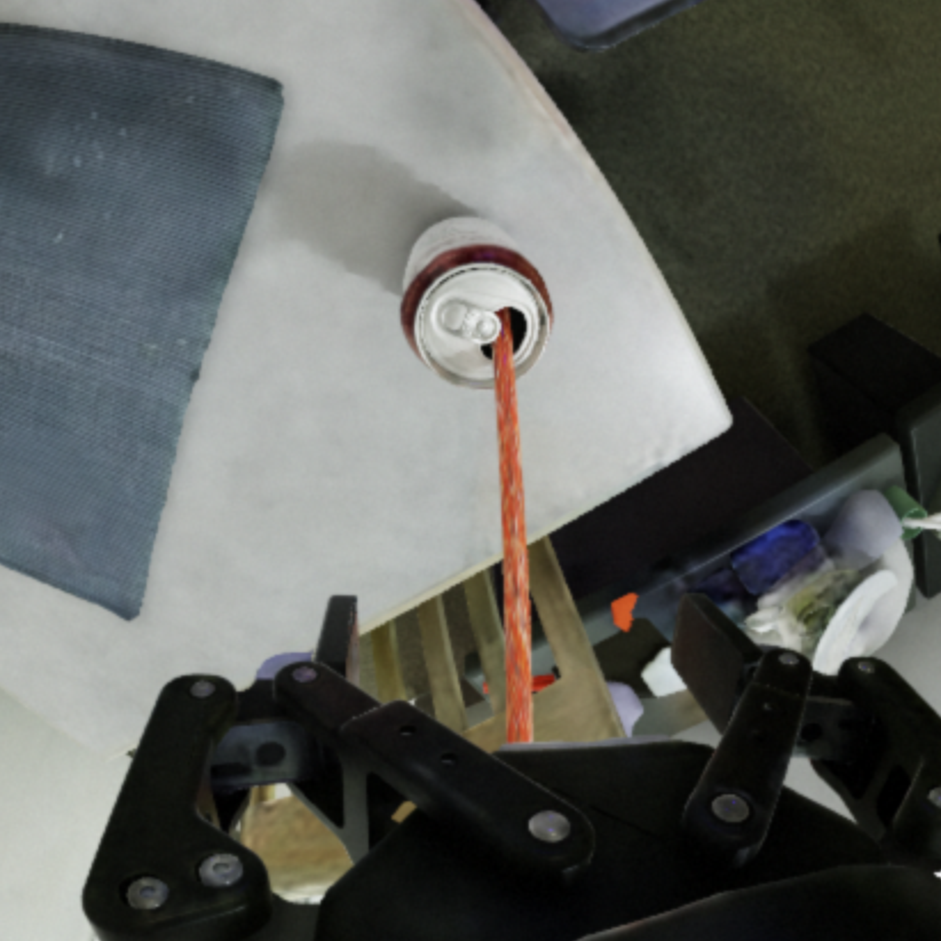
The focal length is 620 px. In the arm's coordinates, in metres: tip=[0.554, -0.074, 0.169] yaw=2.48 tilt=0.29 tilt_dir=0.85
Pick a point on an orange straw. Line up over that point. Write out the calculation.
Orange straw: at (504, 381)
Going straight down, the gripper lands at: (470, 337)
Error right in the image ≈ 0.003 m
Error up in the image ≈ 0.027 m, after correcting for the viewing angle (in raw pixels, the point is below the landing spot)
Image right, in the arm's axes = (cos(yaw), sin(yaw)) = (cos(2.48), sin(2.48)) = (-0.789, 0.614)
Image up, in the arm's axes = (-sin(yaw), cos(yaw)) = (-0.614, -0.789)
Move = error right × image right + error up × image up = 0.003 × (-0.789, 0.614) + 0.027 × (-0.614, -0.789) = (-0.019, -0.019) m
New position = tip + move = (0.554, -0.074) + (-0.019, -0.019) = (0.535, -0.093) m
Length of the move = √((-0.019)² + (-0.019)²) = 0.027 m
Already lined up (within 0.02 m)? 0.027 ≥ 0.02, so no
